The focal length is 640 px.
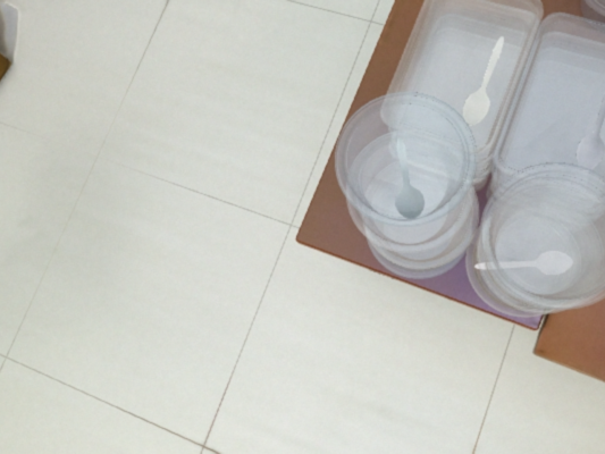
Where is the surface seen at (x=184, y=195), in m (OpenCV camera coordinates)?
(-0.213, -0.056, 1.163)

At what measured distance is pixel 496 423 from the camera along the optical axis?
0.995 metres

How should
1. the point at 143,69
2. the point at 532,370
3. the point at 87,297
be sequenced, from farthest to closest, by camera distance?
the point at 143,69 → the point at 87,297 → the point at 532,370

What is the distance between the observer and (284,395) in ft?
3.463

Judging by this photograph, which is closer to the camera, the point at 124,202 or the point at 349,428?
the point at 349,428

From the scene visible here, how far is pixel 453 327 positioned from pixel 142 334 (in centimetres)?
52.7

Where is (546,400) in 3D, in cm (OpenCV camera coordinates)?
(37.4, 26.6, 99.2)

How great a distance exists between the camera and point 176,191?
116.8 cm

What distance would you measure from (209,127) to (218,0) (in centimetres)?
26.1

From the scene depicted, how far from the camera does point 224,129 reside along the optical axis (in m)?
1.180

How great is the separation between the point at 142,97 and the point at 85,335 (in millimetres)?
454

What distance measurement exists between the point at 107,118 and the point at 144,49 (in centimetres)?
15.4

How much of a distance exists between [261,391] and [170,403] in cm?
15.7

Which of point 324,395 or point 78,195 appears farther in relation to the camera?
point 78,195

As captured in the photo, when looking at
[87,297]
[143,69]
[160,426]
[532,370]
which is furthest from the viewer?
[143,69]

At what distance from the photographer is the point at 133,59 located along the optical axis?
1.244 m

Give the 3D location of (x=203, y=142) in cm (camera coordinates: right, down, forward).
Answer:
(-18.1, -15.5, 118.1)

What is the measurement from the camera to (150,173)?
1184mm

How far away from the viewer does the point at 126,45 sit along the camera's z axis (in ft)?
4.112

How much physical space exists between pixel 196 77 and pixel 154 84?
8.3 cm

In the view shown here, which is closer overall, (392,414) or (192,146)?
(392,414)

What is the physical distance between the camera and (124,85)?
1234 millimetres

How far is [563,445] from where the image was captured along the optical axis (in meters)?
0.974
